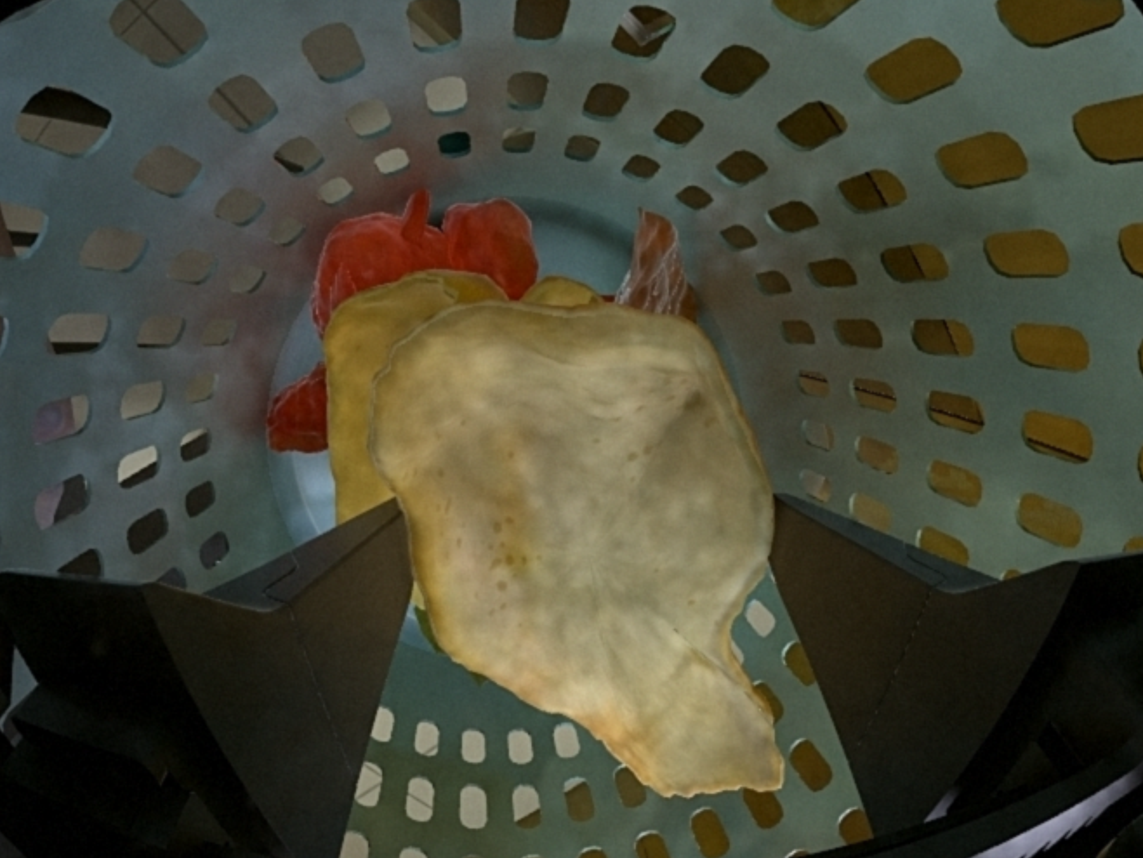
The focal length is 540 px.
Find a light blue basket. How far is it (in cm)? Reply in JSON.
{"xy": [96, 181], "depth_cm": 5.8}
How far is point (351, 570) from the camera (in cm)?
7.6
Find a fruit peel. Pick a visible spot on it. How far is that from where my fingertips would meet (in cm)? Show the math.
Where the fingertips would meet: at (592, 519), depth ≈ 11.2 cm
Fruit peel: at (523, 487), depth ≈ 10.8 cm
Ahead = object depth - fingertip depth = 10.8 - 11.2 = -0.4 cm
Right of the fingertips ≈ -1.4 cm
Down from the fingertips ≈ -0.7 cm
Distance = √(ahead² + right² + down²) = √((-0.4)² + (-1.4)² + (-0.7)²) = 1.6 cm
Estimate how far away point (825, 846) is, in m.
0.12
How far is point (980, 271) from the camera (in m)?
0.08
